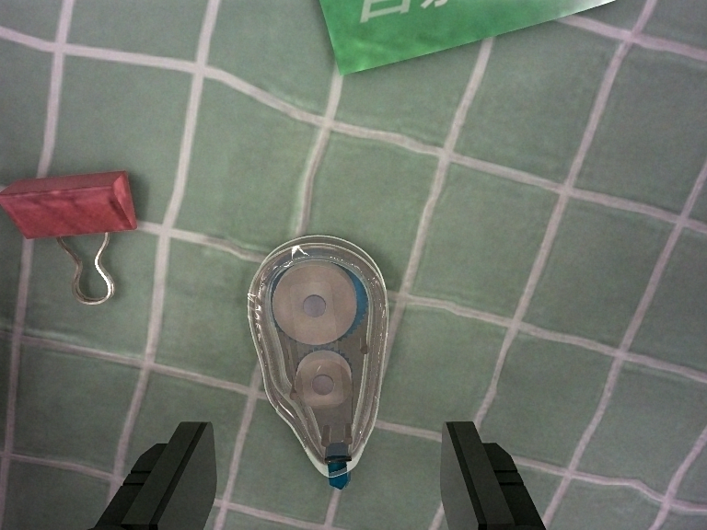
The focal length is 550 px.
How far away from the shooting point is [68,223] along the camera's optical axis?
16.6cm

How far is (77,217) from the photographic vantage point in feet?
0.540

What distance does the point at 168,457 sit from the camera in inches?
4.59

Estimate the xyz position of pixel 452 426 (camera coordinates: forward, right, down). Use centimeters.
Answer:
(12.8, 2.3, 3.8)

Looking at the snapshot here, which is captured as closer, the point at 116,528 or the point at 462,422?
the point at 116,528

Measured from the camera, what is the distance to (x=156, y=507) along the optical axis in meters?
0.102

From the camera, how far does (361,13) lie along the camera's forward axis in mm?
153

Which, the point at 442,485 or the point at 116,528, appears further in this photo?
the point at 442,485

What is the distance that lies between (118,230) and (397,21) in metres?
0.104

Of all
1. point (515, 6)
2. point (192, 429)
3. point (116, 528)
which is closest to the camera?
point (116, 528)

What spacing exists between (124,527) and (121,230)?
97 millimetres

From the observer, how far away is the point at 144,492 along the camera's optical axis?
0.347 feet

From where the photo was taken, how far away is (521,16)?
15.4 centimetres

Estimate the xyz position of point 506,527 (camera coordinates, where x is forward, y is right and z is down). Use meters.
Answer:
(0.098, 0.027, 0.047)

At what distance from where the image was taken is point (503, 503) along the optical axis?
4.05 inches

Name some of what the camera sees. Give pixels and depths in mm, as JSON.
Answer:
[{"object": "correction tape", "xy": [297, 345], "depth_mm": 170}]

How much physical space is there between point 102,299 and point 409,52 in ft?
0.397

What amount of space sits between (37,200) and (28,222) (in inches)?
0.42
